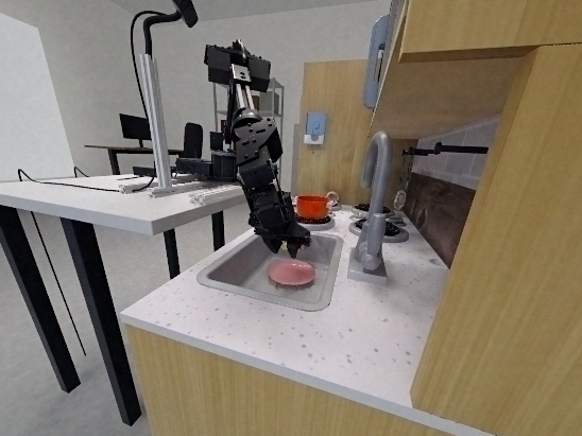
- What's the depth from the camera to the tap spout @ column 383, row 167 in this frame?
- Roughly 29.5 centimetres.
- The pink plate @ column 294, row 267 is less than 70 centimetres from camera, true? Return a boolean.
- true
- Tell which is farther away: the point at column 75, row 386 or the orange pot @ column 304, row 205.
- Looks like the point at column 75, row 386.
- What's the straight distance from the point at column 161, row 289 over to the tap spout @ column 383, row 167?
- Somewhere around 32.6 centimetres.
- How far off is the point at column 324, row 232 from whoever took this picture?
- It's about 49.6 centimetres away.
